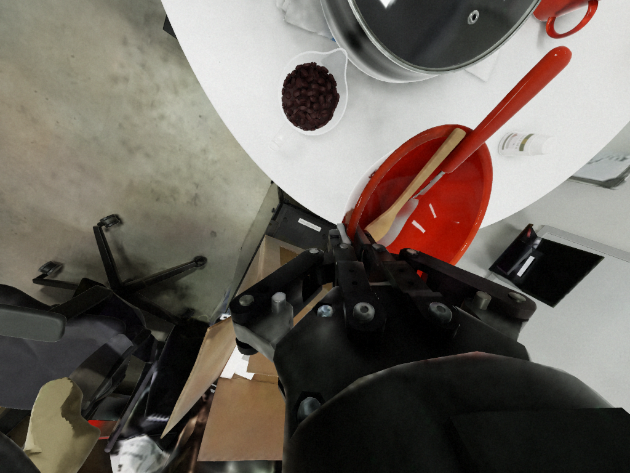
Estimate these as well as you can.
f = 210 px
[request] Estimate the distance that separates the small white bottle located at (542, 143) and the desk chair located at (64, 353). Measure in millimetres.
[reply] 1403 millimetres
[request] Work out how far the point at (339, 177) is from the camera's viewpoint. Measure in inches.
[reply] 15 inches
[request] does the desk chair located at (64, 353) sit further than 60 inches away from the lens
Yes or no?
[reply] no
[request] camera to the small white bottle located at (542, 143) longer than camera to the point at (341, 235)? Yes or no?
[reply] yes
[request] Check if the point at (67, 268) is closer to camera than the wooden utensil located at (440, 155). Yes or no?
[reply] no
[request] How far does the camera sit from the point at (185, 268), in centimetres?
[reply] 105 centimetres
